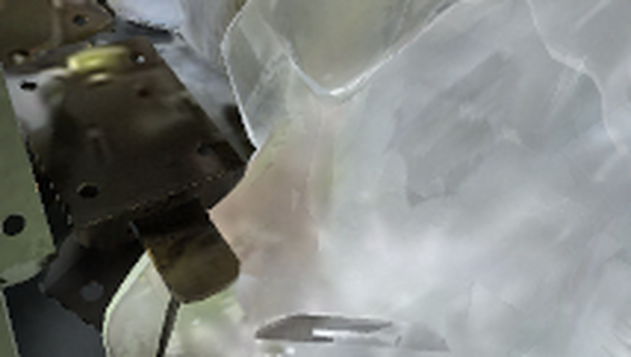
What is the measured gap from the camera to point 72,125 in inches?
5.07

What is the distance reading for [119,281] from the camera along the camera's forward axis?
0.129 meters

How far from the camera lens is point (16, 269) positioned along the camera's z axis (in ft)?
0.365

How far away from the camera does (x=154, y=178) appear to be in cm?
12.6

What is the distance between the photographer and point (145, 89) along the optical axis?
0.142m

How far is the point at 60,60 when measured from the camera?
14.1cm

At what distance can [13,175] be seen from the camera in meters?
0.114

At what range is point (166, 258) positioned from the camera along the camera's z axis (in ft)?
0.394
